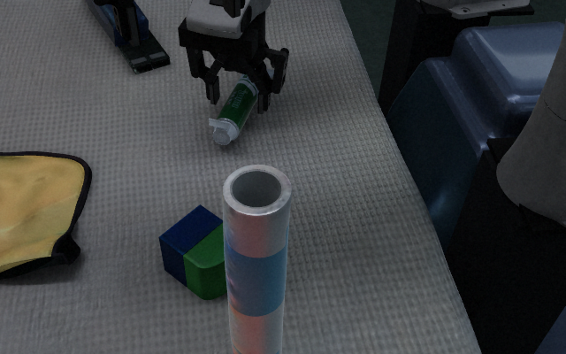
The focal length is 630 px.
How far away from the viewer does pixel [234, 40] sit? (Unit: cm) Answer: 72.0
How far away from the viewer does pixel [5, 151] sit? (Unit: cm) Answer: 85.3
How far away from the viewer does pixel [200, 150] sit? (Unit: cm) Answer: 86.8
How far away from the viewer does pixel [478, 280] sit? (Unit: cm) Answer: 93.2
How far away from the viewer does the toy block at pixel [192, 234] sit? (Unit: cm) Answer: 68.6
How far away from the viewer does the long black bar at pixel [138, 54] sit? (Unit: cm) Answer: 99.3
